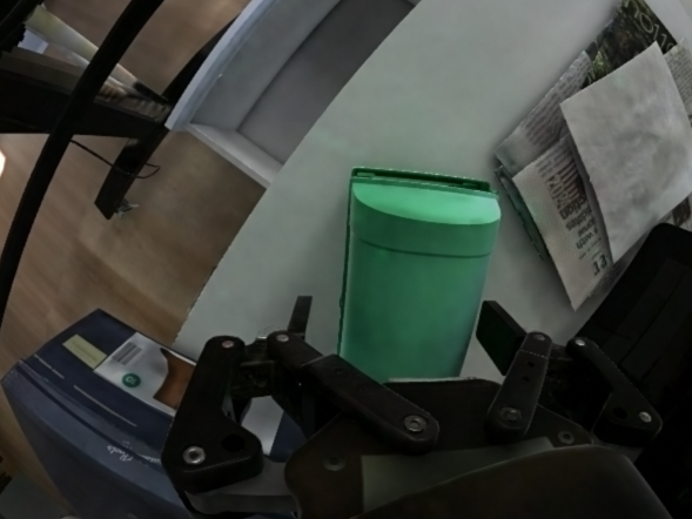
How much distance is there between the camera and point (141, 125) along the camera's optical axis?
1.767 ft

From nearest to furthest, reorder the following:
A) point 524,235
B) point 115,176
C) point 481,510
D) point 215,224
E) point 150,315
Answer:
1. point 481,510
2. point 524,235
3. point 115,176
4. point 215,224
5. point 150,315

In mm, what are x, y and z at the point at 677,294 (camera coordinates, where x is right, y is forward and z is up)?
(231, 141, -25)

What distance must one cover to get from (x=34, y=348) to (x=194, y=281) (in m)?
1.158

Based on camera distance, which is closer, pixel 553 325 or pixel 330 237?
pixel 330 237

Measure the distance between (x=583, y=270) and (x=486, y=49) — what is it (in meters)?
0.185

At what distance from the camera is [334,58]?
0.593 metres

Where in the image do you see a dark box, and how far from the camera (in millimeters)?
[141,382], 205 millimeters

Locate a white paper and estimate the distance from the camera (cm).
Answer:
[609, 136], 16.9 cm

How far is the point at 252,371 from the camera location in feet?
0.335

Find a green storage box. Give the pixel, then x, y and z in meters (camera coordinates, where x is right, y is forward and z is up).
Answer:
(405, 234), at (0.024, 0.128, 0.010)

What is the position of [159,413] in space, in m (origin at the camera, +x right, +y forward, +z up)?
(-0.134, 0.187, -0.111)

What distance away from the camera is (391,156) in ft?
0.682

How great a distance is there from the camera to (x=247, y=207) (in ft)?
2.704

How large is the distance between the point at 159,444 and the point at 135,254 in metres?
0.895

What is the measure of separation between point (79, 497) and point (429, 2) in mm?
519

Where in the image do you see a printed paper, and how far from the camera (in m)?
[528, 141], 0.192 m

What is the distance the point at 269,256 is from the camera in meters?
0.231

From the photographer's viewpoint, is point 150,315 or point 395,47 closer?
point 395,47

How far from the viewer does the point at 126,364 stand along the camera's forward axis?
21.3 centimetres

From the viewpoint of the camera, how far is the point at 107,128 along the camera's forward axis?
1.466 ft
